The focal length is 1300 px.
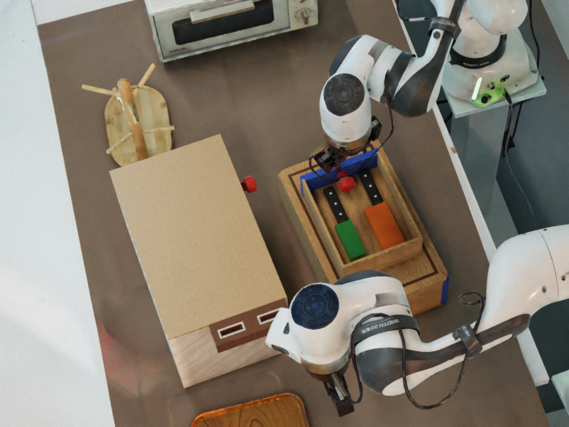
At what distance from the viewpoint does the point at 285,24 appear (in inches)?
113.06

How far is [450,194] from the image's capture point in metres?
2.70

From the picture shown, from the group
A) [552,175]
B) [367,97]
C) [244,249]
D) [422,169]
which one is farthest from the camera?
[552,175]

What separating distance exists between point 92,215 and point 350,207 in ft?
1.83

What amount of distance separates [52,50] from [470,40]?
3.063 ft

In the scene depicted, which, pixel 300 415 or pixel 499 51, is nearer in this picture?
pixel 300 415

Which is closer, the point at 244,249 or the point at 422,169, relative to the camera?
the point at 244,249

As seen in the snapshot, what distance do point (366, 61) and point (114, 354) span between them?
2.637ft

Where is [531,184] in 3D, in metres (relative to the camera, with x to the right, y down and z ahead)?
(0.677, -0.080, 3.559)

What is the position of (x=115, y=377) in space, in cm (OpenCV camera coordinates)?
(-32.9, 32.1, 253.6)

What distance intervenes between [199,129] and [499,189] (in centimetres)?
106.0

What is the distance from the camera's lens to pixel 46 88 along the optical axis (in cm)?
287.9

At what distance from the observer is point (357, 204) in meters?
2.54

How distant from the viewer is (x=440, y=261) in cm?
250.0

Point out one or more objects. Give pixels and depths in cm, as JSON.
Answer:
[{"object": "knife", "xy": [335, 202], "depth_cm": 252.9}, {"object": "wooden mug tree", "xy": [142, 132], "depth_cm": 267.2}, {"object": "cabinet", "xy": [221, 315], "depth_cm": 233.1}, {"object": "orange block", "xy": [377, 213], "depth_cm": 251.3}, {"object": "green block", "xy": [343, 232], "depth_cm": 249.7}, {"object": "wooden drawer", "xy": [319, 271], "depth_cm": 256.1}]

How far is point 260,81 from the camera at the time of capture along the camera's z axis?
2863mm

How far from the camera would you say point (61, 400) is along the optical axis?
2.52 metres

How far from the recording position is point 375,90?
2212mm
